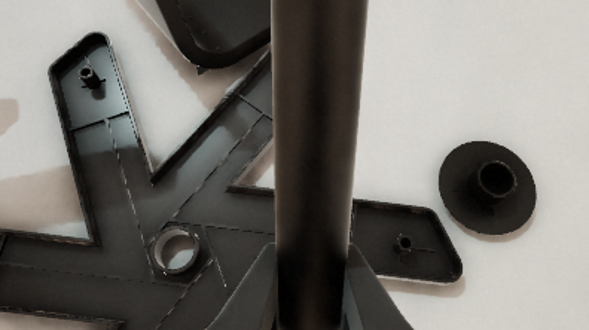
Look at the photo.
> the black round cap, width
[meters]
From the image, the width of the black round cap is estimated at 0.051 m.
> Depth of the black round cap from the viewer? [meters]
The distance from the camera to the black round cap comes out to 0.234 m.
